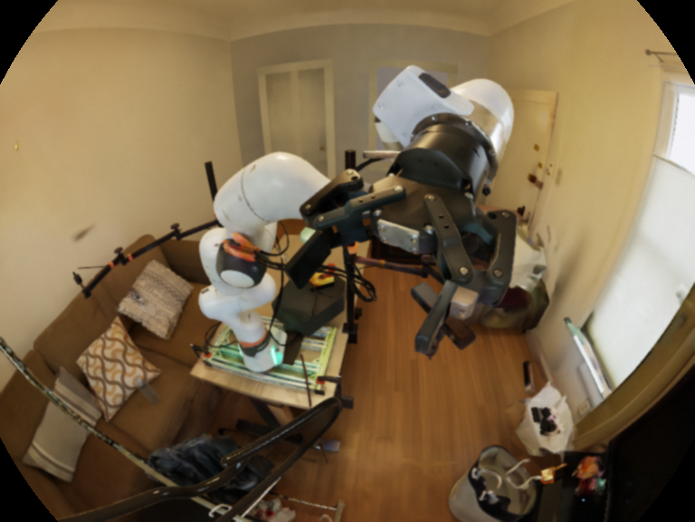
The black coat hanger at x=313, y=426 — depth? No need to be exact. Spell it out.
Seventeen centimetres

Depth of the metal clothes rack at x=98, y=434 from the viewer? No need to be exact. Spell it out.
Forty-three centimetres

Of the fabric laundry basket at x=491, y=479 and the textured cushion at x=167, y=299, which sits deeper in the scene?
The textured cushion

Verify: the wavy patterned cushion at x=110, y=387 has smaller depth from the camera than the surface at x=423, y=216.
No

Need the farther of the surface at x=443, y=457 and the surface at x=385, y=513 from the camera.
The surface at x=443, y=457

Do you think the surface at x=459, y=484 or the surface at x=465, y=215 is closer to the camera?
The surface at x=465, y=215

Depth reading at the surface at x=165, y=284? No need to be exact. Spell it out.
One hundred fifty-three centimetres

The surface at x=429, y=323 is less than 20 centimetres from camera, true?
Yes

